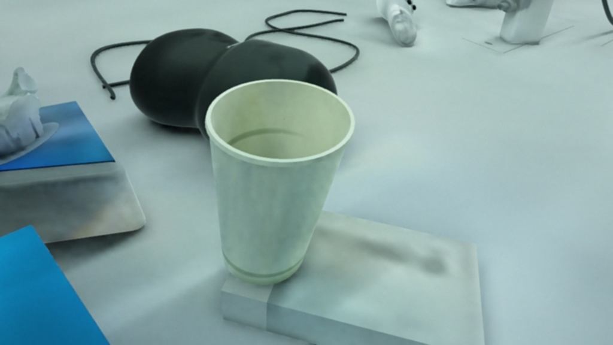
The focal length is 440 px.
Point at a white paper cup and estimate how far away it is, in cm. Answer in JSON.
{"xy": [284, 164], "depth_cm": 16.5}
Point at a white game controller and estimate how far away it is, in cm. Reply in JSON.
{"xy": [393, 13], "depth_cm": 59.6}
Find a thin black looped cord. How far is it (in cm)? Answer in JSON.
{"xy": [266, 21], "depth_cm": 60.8}
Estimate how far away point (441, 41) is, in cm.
60.5
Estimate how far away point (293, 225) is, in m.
0.194
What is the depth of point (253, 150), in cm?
23.6
